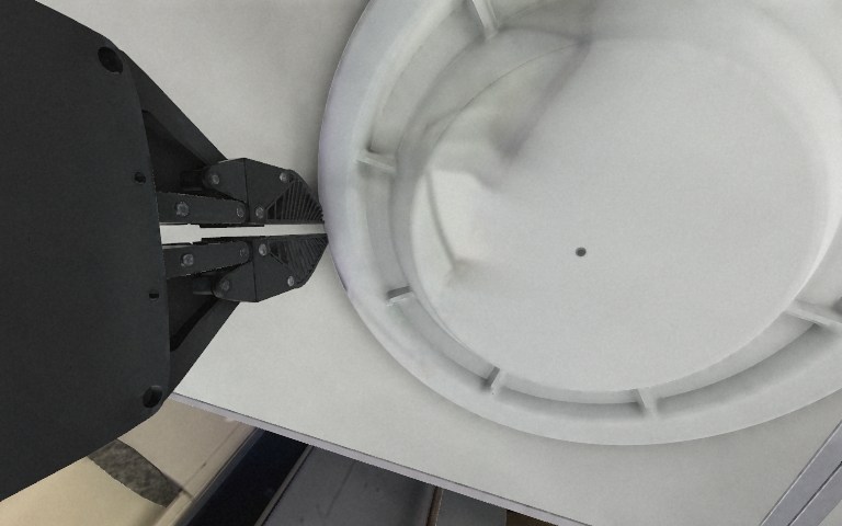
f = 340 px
point x=396, y=392 lateral offset from jaws = right: 4 centimeters
hand move to point x=773, y=507 = right: 26 centimeters, then down: 15 centimeters, then forward: 1 centimeter
point x=616, y=454 left/right from fingers = right: 18 centimeters
fingertips to point x=616, y=454 along approach axis = 2 centimeters
point x=396, y=392 approach depth from the jaw tips = 4 centimeters
Cam-frame end effector up/down to face point x=616, y=454 = down
